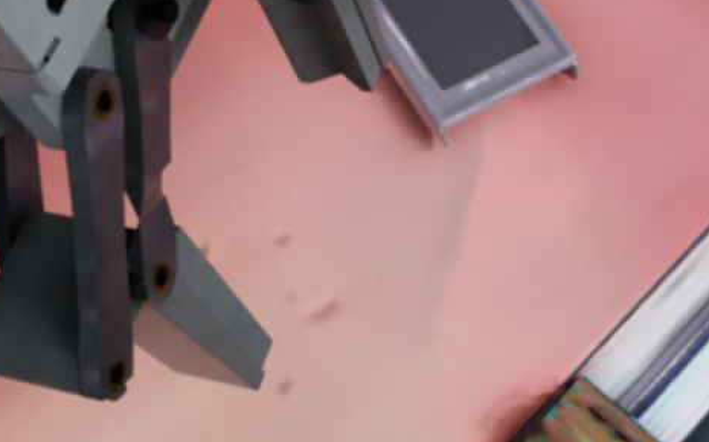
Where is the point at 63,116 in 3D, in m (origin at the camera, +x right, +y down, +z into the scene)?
(-0.046, -0.017, 0.191)

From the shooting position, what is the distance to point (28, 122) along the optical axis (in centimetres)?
19.3

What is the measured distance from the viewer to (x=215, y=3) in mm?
420

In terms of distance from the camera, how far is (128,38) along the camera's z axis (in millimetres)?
198

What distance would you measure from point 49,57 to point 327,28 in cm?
12.6

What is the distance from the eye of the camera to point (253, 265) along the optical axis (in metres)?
0.384

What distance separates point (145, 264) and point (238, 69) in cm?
20.7

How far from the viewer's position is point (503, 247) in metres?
0.390

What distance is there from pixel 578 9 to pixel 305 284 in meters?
0.147

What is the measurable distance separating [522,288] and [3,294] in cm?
20.4

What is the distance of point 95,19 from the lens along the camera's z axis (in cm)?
18.2

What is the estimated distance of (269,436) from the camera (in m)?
0.363

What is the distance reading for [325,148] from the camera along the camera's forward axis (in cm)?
40.1

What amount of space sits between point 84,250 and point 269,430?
17.6 cm

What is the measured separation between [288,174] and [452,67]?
0.066 meters

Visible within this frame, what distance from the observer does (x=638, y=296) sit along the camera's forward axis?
1.263 feet

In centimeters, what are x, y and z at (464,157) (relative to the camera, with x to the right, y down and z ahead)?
(3.8, -2.2, 40.2)

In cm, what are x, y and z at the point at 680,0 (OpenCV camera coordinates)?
(12.3, -8.4, 43.1)
